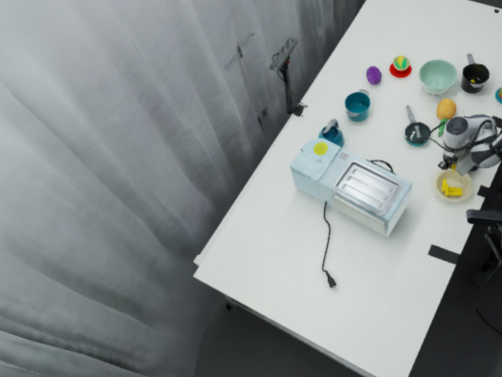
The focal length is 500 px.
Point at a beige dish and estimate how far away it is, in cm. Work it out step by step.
Location: (454, 181)
Edge pixels: (433, 180), (472, 191)
Size in the image = sqrt((472 - 433)^2 + (191 - 180)^2) = 41 px
True size: about 16.0 cm
Depth = focal length * true size / size in the image = 500 * 16.0 / 41 = 195.1 cm
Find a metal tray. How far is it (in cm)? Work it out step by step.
Location: (362, 180)
Edge pixels: (341, 173), (393, 201)
Size in the image = sqrt((393 - 341)^2 + (201 - 173)^2) = 59 px
True size: about 22.7 cm
Depth = focal length * true size / size in the image = 500 * 22.7 / 59 = 192.4 cm
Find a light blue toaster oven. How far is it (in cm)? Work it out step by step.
Location: (322, 174)
Edge pixels: (300, 151), (404, 209)
Size in the image = sqrt((404 - 300)^2 + (209 - 151)^2) = 119 px
True size: about 46.8 cm
Depth = focal length * true size / size in the image = 500 * 46.8 / 119 = 196.6 cm
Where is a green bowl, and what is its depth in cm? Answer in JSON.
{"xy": [430, 74], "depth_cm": 230.1}
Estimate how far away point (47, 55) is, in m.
1.25
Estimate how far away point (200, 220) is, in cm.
231.6
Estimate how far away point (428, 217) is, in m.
2.02
